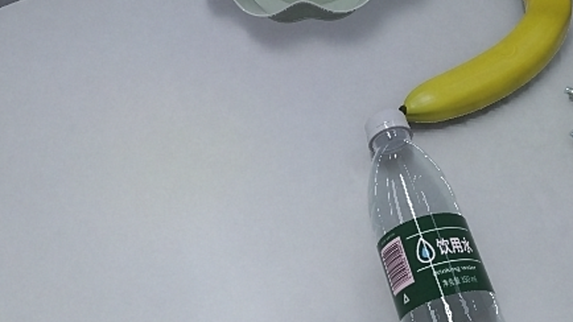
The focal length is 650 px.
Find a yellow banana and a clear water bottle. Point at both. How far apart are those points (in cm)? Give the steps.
Yellow banana: pixel (445, 96), depth: about 46.9 cm
Clear water bottle: pixel (469, 313), depth: about 36.6 cm
Offset across the image: about 14.2 cm
Depth offset = 46.9 - 36.6 = 10.3 cm
Distance = sqrt(offset across the image^2 + depth offset^2) = sqrt(14.2^2 + 10.3^2) = 17.5 cm
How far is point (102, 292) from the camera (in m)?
0.47
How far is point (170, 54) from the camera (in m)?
0.57
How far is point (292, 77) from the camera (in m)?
0.54
